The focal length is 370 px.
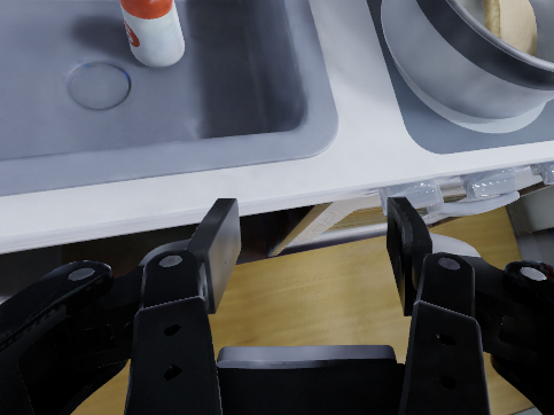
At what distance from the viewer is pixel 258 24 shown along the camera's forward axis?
0.253 meters

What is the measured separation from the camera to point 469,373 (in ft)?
0.177

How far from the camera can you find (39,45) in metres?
0.251

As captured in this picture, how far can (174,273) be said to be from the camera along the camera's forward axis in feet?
0.297

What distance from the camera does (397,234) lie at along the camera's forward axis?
0.395 feet

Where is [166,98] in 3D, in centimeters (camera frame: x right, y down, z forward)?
(-7.0, -7.6, 25.4)

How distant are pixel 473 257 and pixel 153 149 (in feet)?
0.442

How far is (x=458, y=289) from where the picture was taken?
7.8cm

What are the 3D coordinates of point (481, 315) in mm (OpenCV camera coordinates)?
(50, 26, 88)

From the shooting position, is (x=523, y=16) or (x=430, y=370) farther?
(x=523, y=16)

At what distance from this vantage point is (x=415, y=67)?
18.2 centimetres

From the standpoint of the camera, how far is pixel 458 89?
6.85 inches

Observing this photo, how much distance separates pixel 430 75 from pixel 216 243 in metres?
0.143

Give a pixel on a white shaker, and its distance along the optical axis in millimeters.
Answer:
(145, 26), 219 millimeters

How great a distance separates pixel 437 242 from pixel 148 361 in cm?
7.7

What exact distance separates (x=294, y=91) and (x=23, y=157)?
4.89 inches
